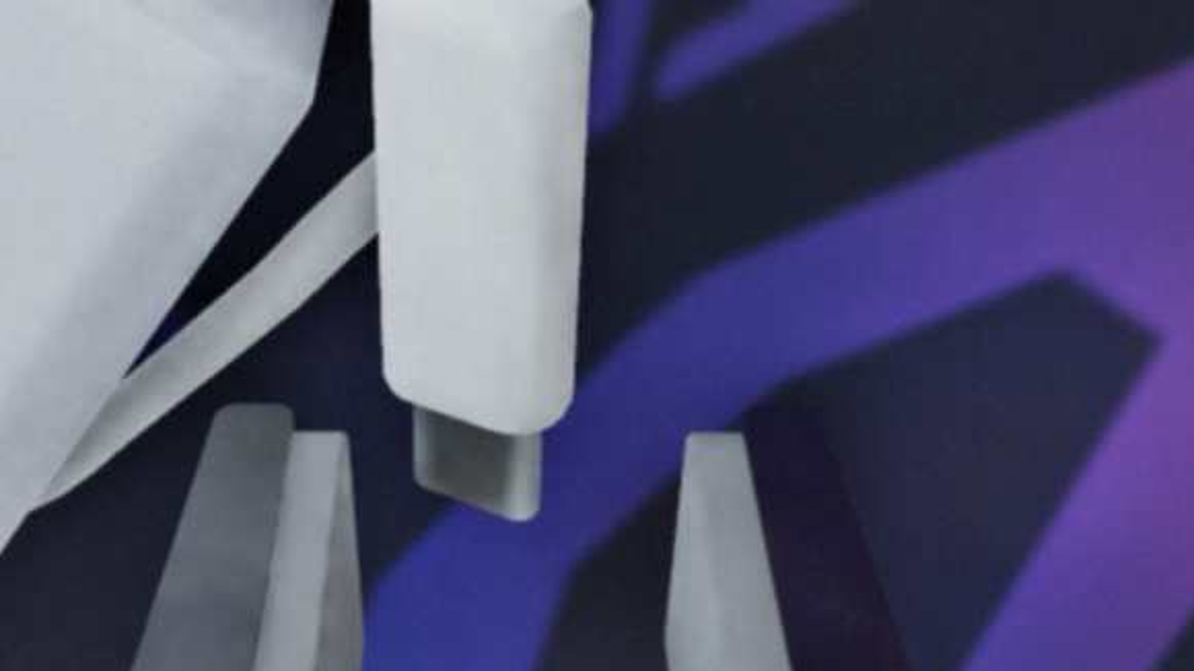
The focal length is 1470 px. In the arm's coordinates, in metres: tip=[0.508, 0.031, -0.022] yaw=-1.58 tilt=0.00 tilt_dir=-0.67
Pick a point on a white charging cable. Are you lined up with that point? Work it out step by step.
White charging cable: at (274, 297)
Where the gripper would land: (510, 265)
Offset right in the picture ≈ -0.015 m
Offset up in the picture ≈ 0.008 m, after correcting for the viewing angle (in raw pixels, the point is below the landing spot)
Picture right, in the arm's axes = (cos(yaw), sin(yaw)) = (cos(-1.58), sin(-1.58)) = (-0.009, -1.000)
Picture up, in the arm's axes = (-sin(yaw), cos(yaw)) = (1.000, -0.009)
Move = offset right × picture right + offset up × picture up = -0.015 × (-0.009, -1.000) + 0.008 × (1.000, -0.009) = (0.008, 0.015) m
Target = tip + move = (0.508, 0.031) + (0.008, 0.015) = (0.516, 0.046) m
Distance to move = √(0.008² + 0.015²) = 0.017 m
Lined up (within 0.02 m)? 0.017 < 0.02, so yes
